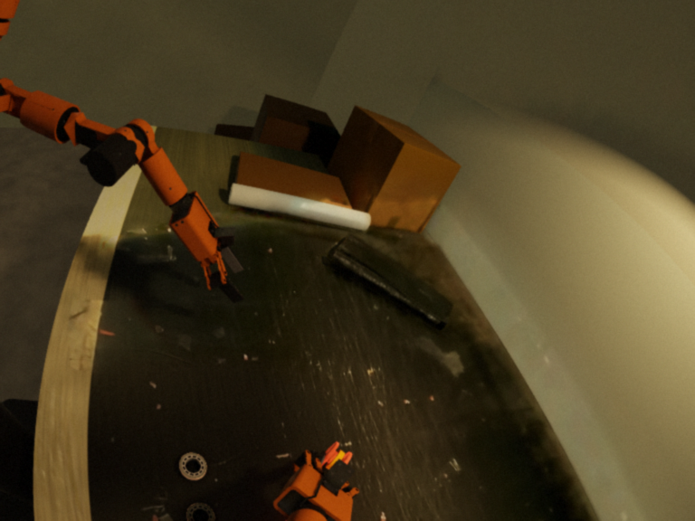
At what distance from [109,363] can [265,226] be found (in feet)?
1.990

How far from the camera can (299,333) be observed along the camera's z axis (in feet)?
2.384

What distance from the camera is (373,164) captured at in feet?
3.896

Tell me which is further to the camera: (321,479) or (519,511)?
(519,511)

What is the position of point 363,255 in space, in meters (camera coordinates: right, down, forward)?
(0.049, -0.015, 1.009)

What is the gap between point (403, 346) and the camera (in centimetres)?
83.1

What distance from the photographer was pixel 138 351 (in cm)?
51.4

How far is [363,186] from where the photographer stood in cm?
123.3

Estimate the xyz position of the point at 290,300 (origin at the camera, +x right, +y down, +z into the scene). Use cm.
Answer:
(-13.8, 9.8, 79.0)

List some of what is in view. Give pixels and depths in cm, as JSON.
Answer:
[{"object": "tape roll", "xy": [195, 477], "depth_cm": 39.2}, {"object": "long white cylinder", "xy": [342, 215], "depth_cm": 110.6}, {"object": "cardboard box", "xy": [401, 164], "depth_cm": 109.9}]

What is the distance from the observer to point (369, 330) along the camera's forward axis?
0.827 m

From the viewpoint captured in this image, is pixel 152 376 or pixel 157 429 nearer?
pixel 157 429

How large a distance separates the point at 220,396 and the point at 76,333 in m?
0.311

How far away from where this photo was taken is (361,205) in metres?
1.236

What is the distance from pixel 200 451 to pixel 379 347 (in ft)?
1.602

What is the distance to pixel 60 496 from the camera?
0.260 metres

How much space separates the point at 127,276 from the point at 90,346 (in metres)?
0.197

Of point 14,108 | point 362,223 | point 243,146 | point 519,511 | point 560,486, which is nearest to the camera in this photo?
point 14,108
